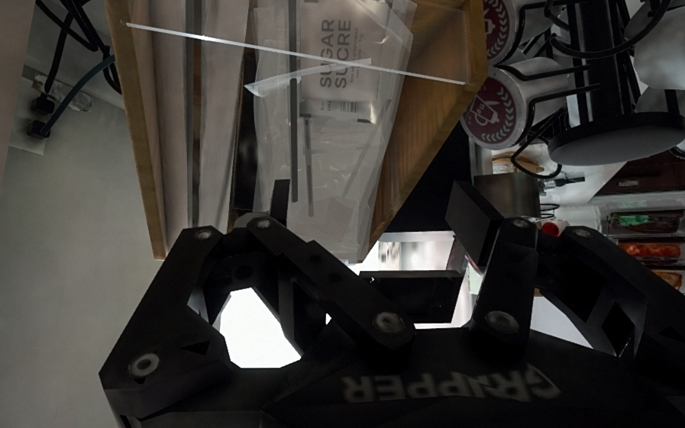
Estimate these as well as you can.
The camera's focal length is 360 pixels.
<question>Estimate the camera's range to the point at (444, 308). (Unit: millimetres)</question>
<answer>115</answer>
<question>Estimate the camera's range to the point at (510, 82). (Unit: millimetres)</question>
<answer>198</answer>
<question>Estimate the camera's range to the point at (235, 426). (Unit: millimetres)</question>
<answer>74</answer>
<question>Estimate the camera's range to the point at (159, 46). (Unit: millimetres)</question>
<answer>171</answer>
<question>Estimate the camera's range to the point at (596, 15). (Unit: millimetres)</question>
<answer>237</answer>
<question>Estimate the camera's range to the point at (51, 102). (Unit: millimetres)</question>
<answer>541</answer>
